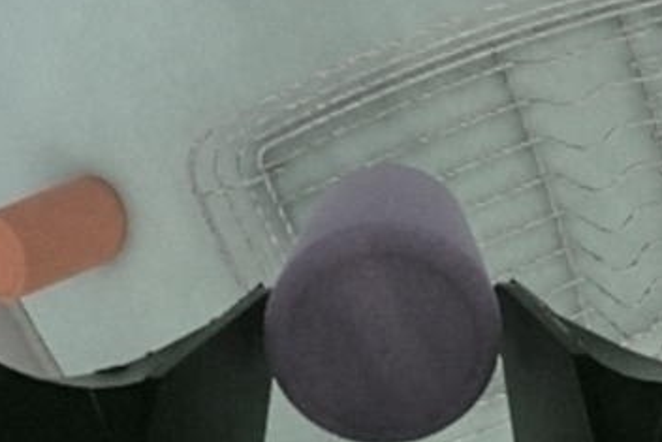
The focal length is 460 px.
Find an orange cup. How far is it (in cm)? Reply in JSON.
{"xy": [32, 239], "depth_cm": 25.2}
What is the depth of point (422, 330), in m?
0.112
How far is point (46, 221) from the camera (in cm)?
26.9
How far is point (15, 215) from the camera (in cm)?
24.6
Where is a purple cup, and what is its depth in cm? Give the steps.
Pixel: (388, 354)
Edges: (288, 257), (497, 362)
Apparent size = √((497 - 288)² + (362 - 257)²) = 234 px
True size ≈ 5.8 cm
Depth = focal length × true size / apparent size = 460 × 5.8 / 234 = 11.4 cm
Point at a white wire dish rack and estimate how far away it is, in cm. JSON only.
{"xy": [190, 168], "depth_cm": 24.2}
